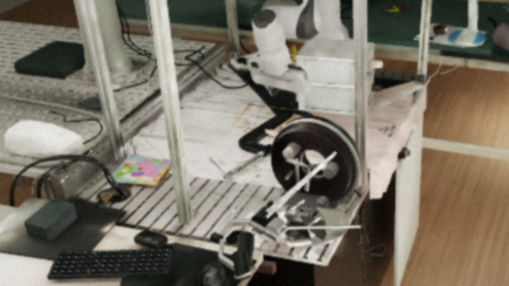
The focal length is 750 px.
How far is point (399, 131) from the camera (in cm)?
242.4
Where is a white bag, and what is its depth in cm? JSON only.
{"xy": [19, 143], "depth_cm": 211.3}
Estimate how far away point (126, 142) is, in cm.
235.9
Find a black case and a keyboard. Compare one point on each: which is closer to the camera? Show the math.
Black case: at (70, 59), depth ≈ 266.6 cm
Keyboard: at (95, 266), depth ≈ 179.4 cm
Depths: 179.4 < 266.6
Answer: keyboard
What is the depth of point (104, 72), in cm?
212.3
